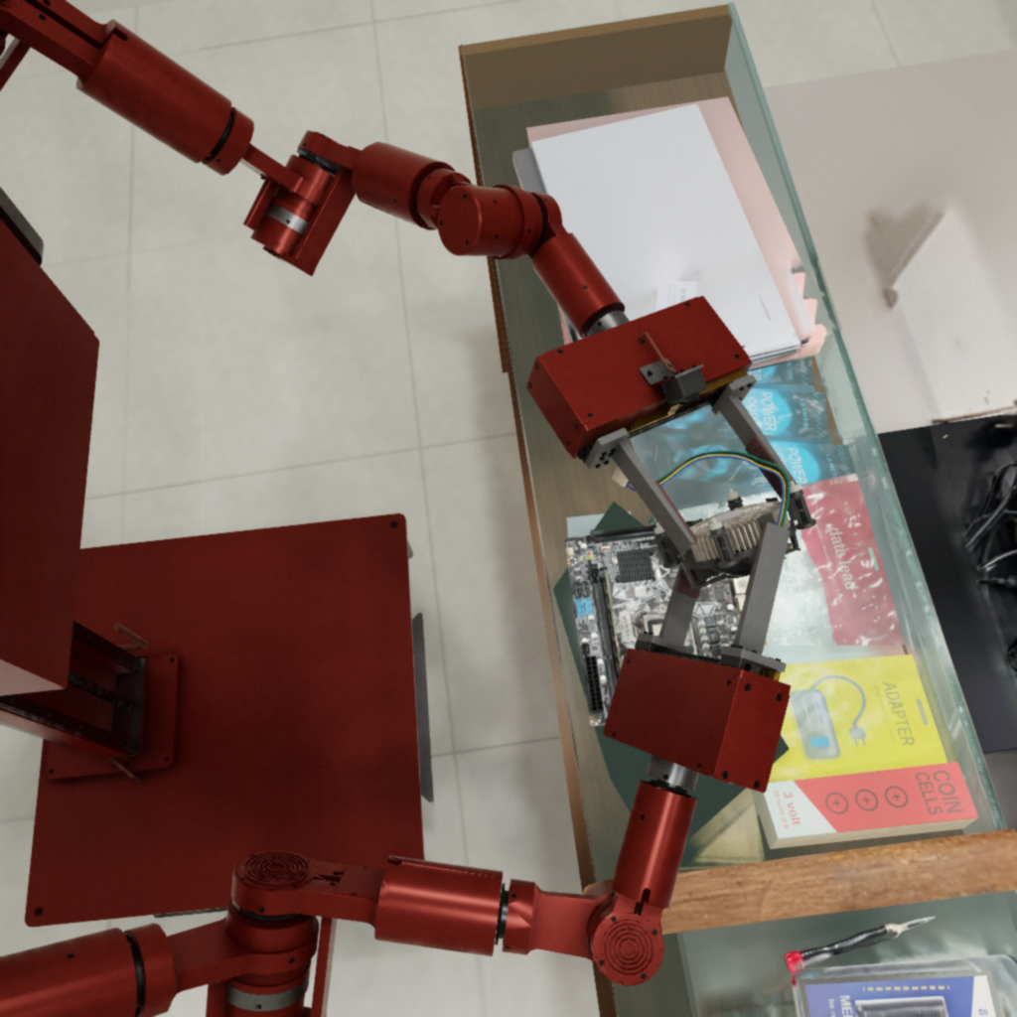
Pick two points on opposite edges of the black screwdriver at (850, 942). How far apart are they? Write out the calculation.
Actual size ~ 12.9 cm
Endpoints: (786, 964), (931, 916)
Size in pixels = sqrt((931 - 786)**2 + (964 - 916)**2) = 153 px
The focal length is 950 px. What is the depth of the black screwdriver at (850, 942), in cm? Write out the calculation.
Distance from the camera = focal length * actual size / size in pixels = 950 * 12.9 / 153 = 80.1 cm
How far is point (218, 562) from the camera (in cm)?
151.5
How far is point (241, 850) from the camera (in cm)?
133.9
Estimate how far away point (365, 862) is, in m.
1.32
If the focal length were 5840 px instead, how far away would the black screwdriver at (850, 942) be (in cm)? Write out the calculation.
Distance from the camera = focal length * actual size / size in pixels = 5840 * 12.9 / 153 = 492.4 cm
